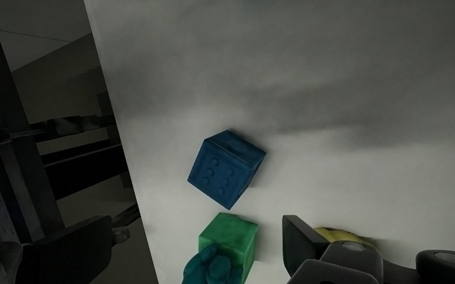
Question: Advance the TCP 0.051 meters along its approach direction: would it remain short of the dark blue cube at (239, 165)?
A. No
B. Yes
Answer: B. Yes

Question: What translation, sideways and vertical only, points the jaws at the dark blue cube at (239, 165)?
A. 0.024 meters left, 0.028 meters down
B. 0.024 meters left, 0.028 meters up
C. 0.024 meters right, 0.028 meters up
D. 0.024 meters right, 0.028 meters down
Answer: C. 0.024 meters right, 0.028 meters up

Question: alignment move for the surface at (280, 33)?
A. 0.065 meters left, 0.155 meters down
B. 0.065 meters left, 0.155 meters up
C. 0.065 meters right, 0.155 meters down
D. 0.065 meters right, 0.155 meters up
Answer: D. 0.065 meters right, 0.155 meters up

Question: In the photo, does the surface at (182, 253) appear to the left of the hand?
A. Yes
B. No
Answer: A. Yes

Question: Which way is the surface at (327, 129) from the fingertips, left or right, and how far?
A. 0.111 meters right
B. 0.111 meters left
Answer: A. 0.111 meters right

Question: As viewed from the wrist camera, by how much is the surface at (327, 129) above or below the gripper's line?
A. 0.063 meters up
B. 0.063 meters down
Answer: A. 0.063 meters up

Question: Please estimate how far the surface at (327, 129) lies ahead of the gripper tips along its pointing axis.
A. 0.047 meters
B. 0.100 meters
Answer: B. 0.100 meters

